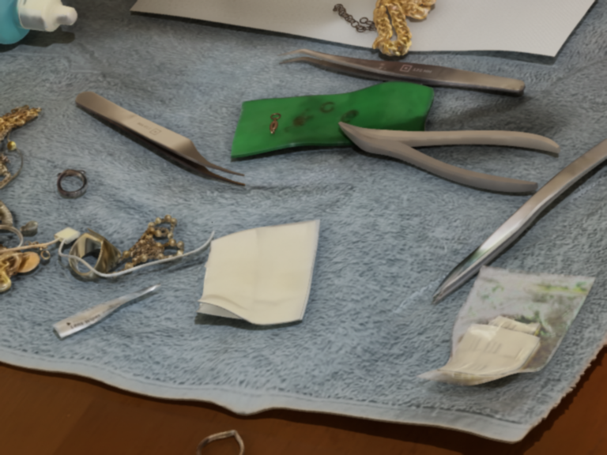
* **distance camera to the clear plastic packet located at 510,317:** 895mm
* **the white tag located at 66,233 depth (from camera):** 999mm
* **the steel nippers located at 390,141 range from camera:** 995mm
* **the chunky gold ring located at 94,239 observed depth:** 983mm
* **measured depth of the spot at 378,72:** 1041mm
